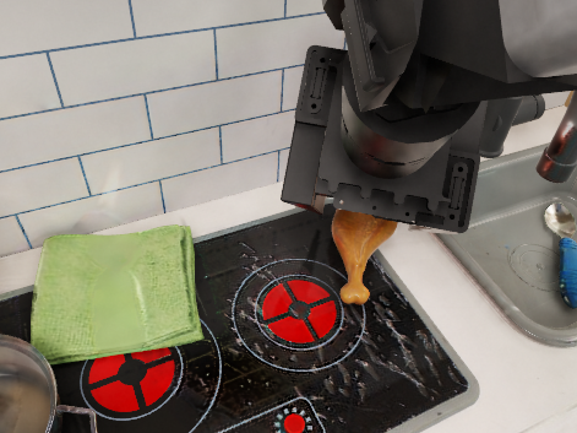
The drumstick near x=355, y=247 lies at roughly 0.366 metres from the camera.
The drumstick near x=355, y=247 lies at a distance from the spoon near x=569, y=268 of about 0.229 metres.
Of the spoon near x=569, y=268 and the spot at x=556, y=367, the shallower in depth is the spot at x=556, y=367.
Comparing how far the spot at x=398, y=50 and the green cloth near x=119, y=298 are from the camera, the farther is the green cloth near x=119, y=298.
